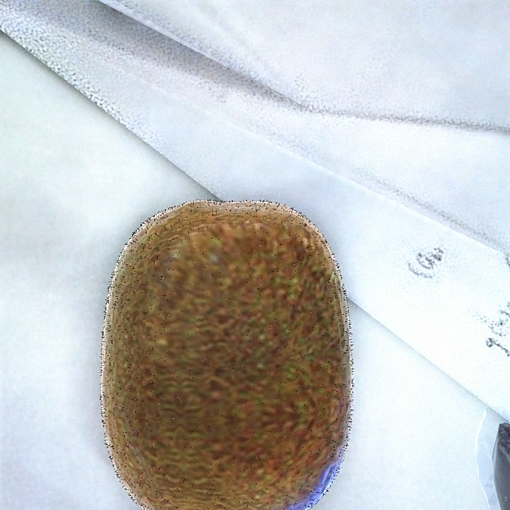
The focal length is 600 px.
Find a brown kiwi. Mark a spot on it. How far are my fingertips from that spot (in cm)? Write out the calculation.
Where the fingertips would meet: pixel (233, 446), depth ≈ 10.8 cm
Brown kiwi: pixel (204, 306), depth ≈ 10.5 cm
Forward = object depth − fingertip depth = 10.5 − 10.8 = -0.3 cm
Right of the fingertips ≈ -0.5 cm
Down from the fingertips ≈ -2.6 cm
Distance = √(forward² + right² + down²) = √((-0.3)² + (-0.5)² + (-2.6)²) = 2.7 cm
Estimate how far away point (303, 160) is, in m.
0.159
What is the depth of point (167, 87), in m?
0.158
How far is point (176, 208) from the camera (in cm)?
12.1
